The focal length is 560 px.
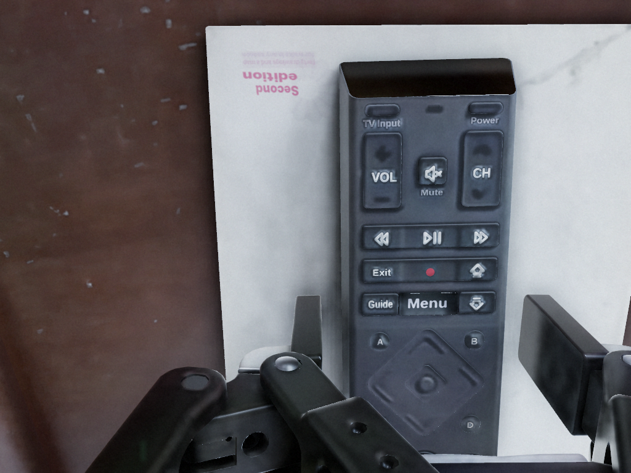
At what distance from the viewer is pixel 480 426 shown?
15.8 cm

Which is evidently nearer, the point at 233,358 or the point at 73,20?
the point at 73,20

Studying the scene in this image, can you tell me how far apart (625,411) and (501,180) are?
0.066 metres

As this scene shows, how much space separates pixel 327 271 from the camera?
16.5 cm

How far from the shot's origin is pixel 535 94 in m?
0.151

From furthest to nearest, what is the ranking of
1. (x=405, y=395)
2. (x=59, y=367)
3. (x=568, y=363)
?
(x=59, y=367) > (x=405, y=395) > (x=568, y=363)

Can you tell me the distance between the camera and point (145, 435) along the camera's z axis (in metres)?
0.094

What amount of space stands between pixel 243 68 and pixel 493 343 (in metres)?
0.101

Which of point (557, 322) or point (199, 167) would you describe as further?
point (199, 167)

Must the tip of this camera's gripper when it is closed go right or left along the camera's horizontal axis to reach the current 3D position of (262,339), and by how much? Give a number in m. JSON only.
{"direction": "left", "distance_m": 0.047}

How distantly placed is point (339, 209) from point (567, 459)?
0.088 m

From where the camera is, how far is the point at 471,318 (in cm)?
15.1

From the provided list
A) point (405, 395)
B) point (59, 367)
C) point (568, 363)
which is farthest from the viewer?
point (59, 367)

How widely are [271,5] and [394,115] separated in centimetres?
4.7

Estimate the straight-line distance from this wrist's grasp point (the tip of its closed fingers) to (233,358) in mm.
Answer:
58

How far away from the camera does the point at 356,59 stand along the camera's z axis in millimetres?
148

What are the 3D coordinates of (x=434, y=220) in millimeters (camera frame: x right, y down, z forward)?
(31, -4, 145)

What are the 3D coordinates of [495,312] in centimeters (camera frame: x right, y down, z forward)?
(4.9, 2.1, 15.1)

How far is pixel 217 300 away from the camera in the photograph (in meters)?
0.176

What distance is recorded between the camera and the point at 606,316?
0.170 meters

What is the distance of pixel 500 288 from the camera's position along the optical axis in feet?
0.489

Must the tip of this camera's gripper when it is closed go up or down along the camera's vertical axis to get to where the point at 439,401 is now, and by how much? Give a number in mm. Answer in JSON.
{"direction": "down", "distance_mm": 22}

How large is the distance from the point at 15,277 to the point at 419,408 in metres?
0.129

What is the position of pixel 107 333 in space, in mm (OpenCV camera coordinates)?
(-67, 31, 179)

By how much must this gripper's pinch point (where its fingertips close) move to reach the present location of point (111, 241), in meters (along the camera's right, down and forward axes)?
(-0.093, -0.023, 0.003)

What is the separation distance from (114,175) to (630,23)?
152 mm

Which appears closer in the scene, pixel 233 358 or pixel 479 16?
pixel 479 16
